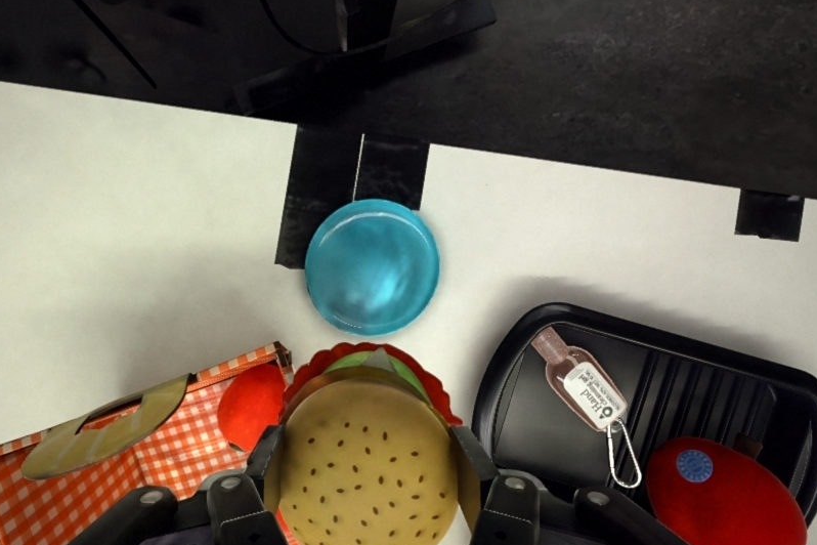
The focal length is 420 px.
What planar nudge makes the fingers point straight at the blue plate at (385,283), in cm? Digits only. Use signs: + is left and down.

-1.9, -4.8

Determine the left-right offset of the hand sanitizer bottle at (569,369) from the fingertips. In cm, please. Digits only. Positive means left.

-14.9

What distance along the pointing axis separates the jaws from the hand sanitizer bottle at (569,369), in cm? Digits only.

14.2

How far past the fingertips, in the pointing direction, is the blue plate at (385,283), in cm? Digits only.

15.5

